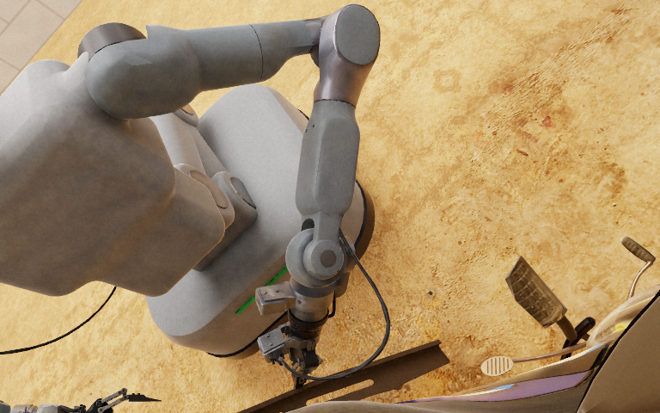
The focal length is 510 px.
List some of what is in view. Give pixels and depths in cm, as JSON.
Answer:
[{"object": "motorcycle pedal", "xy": [501, 362], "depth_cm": 67.6}]

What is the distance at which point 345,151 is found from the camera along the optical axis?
2.595ft

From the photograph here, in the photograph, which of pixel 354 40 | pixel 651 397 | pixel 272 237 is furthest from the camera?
pixel 272 237

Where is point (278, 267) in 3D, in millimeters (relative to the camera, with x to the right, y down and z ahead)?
(-110, 129, 1090)

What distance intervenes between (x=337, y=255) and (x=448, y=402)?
0.368 metres

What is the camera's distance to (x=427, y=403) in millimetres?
421

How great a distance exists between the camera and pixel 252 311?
44.81 inches

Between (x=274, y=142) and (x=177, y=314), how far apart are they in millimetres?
449

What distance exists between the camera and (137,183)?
2.396ft

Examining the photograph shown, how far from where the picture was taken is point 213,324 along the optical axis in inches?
44.14

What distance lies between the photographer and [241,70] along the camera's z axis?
0.748m

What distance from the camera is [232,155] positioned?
1.261m

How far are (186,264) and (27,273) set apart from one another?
0.247 meters

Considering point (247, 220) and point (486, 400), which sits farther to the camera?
point (247, 220)

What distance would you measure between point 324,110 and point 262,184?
39.8 centimetres

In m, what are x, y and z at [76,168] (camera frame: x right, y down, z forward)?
(-0.332, -0.050, 0.671)

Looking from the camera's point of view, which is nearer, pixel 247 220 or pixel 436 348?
pixel 436 348

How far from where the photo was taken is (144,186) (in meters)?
0.739
